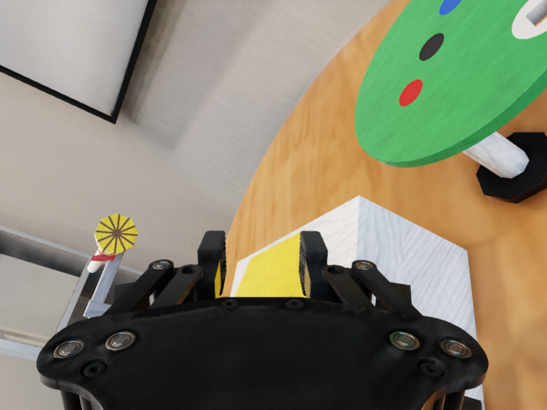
> Where along the depth axis is the post located at (538, 155), counting from the camera?
A: 0.66 m
B: 0.20 m
C: 0.30 m
D: 0.44 m
B
> Length of the straight line joining the post located at (538, 155) and the broom located at (122, 228)?
A: 0.26 m
B: 0.45 m
A
> whether the broom located at (122, 228) is farther from the viewer than the surface at (56, 198)
A: Yes
B: No
B
> depth from camera for the surface at (545, 407)
A: 0.05 m
B: 0.16 m
C: 0.09 m
B
> depth of the surface at (163, 346)
A: 0.08 m
B: 0.15 m
A
